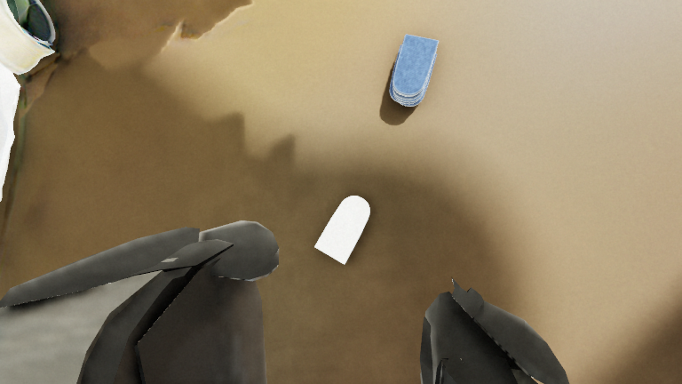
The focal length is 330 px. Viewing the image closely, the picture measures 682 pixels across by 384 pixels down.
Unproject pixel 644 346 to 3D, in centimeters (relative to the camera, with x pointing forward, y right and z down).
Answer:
(15.5, 14.4, 7.3)

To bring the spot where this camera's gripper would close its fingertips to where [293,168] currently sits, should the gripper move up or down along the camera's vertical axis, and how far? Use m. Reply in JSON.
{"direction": "up", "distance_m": 0.043}

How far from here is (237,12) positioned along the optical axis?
22.4 centimetres

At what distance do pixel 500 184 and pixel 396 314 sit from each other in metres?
0.090

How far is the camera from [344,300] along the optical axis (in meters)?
0.175

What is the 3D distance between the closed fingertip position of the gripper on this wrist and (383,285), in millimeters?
107

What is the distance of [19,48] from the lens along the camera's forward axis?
20.5 cm

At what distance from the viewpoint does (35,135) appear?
0.729 feet

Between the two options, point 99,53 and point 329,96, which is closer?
point 329,96

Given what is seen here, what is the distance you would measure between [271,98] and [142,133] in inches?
3.46

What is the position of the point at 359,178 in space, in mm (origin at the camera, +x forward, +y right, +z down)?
(189, 11, -8)

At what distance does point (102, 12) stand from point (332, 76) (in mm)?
182

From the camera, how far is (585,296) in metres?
0.162

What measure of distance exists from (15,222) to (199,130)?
132 mm

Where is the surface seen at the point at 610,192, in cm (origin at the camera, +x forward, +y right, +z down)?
(17.1, 14.1, 0.0)

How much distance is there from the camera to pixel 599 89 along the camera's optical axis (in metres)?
0.183

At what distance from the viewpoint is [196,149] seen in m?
0.205

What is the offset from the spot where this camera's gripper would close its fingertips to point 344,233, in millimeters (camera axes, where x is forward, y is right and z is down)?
(109, 0, -6)

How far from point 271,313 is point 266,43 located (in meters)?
0.169

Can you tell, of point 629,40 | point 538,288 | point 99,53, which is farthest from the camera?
point 99,53

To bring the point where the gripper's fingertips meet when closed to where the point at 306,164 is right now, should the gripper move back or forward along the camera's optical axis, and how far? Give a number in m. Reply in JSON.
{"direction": "forward", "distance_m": 0.123}

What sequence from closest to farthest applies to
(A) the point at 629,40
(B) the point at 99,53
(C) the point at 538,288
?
(C) the point at 538,288 < (A) the point at 629,40 < (B) the point at 99,53

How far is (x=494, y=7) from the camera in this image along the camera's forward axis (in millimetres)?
202

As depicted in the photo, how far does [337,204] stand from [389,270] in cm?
4.7

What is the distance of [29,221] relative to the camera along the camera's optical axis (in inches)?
8.20

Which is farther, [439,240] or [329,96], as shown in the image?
[329,96]

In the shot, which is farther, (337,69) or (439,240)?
(337,69)
